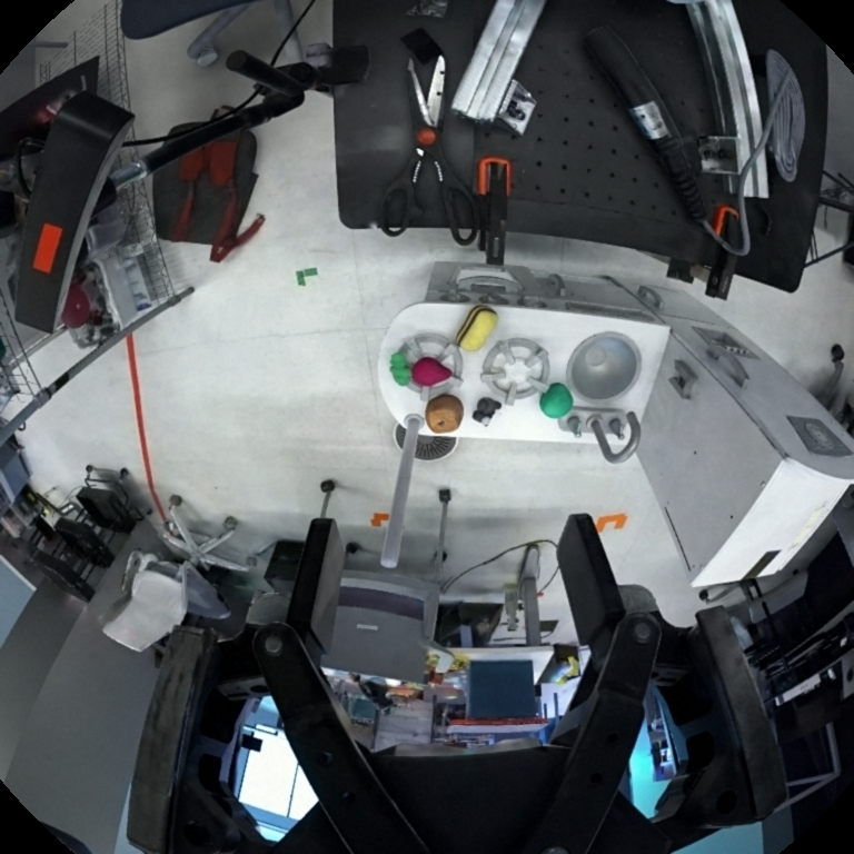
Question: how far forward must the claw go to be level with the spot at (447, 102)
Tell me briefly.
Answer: Around 0.319 m forward.

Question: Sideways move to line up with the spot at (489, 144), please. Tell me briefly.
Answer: Around 0.051 m right.

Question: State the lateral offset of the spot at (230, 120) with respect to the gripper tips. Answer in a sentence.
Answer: I'd say 0.172 m left.

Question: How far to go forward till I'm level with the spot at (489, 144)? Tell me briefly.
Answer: 0.306 m.

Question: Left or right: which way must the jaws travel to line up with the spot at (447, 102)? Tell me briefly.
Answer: From what I can see, right.

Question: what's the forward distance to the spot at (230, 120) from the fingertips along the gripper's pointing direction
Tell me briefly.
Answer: 0.244 m ahead.

